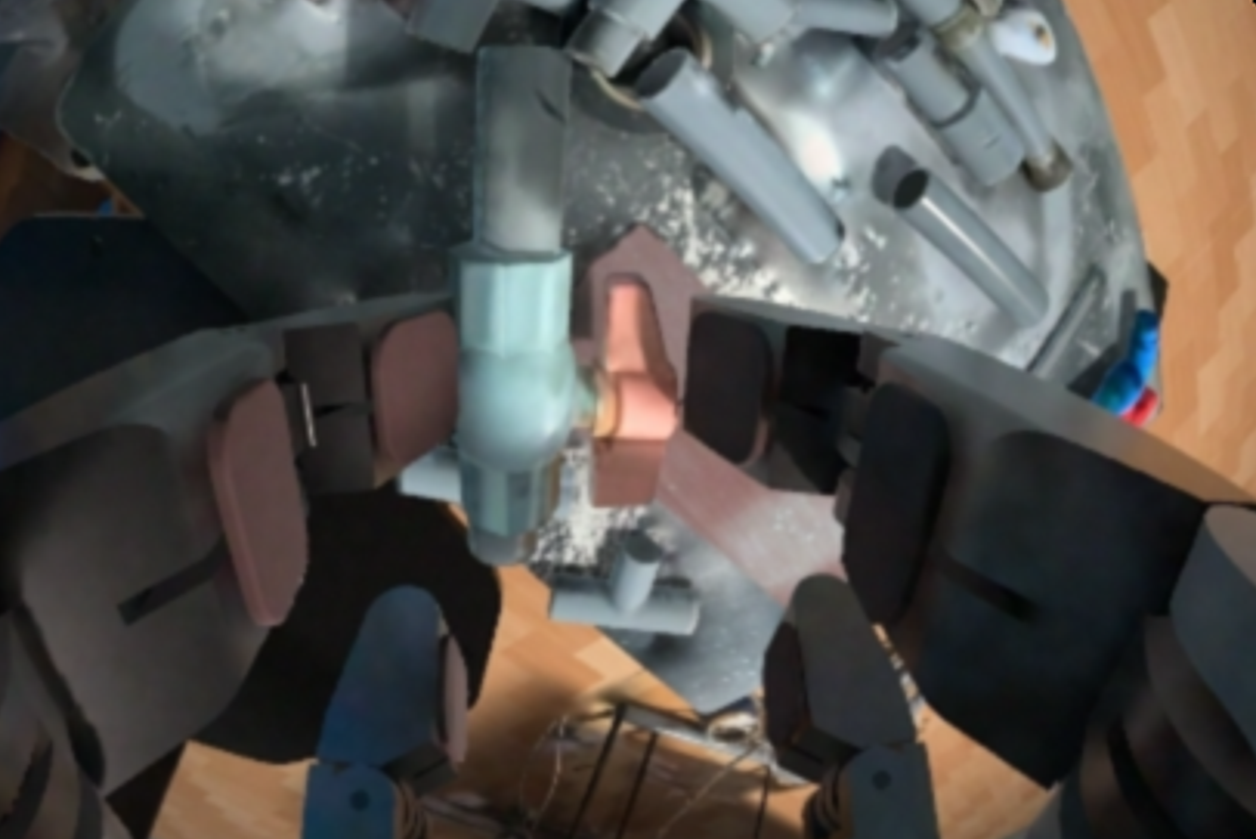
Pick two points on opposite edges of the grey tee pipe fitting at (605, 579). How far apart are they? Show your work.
Actual span ~ 8.3 cm
Edges: (554, 574), (695, 588)
Span in pixels = sqrt((695 - 554)**2 + (588 - 574)**2) = 142 px
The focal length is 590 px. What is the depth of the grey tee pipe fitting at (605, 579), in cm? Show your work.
Distance from the camera = focal length * actual span / span in pixels = 590 * 8.3 / 142 = 34.5 cm
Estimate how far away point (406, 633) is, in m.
0.149
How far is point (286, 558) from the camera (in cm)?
7.3
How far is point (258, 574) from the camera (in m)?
0.063
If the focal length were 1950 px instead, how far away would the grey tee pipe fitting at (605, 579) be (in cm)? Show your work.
Distance from the camera = focal length * actual span / span in pixels = 1950 * 8.3 / 142 = 114.0 cm
